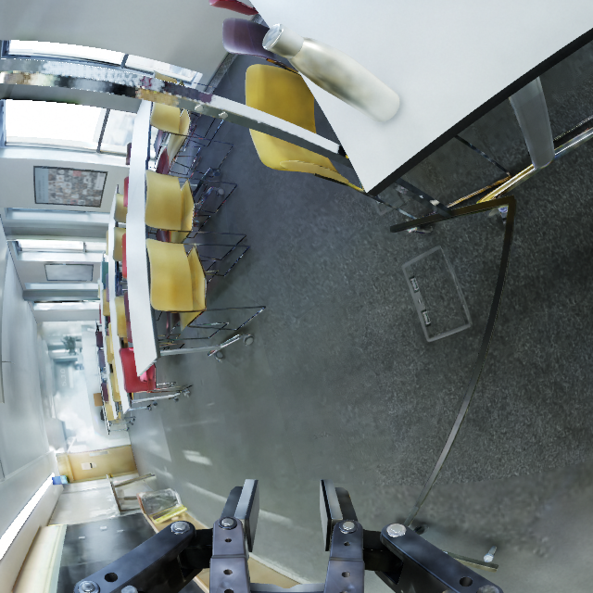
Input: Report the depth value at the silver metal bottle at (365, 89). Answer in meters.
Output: I'd estimate 0.369 m.
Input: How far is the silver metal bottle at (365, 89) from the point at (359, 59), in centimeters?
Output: About 20.6 cm.
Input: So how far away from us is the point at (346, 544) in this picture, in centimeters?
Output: Approximately 8.5 cm.
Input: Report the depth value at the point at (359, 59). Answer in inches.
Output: Depth: 18.7 in.
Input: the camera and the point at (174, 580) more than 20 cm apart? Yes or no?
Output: no
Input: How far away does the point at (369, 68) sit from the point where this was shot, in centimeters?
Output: 46.1 cm or so.
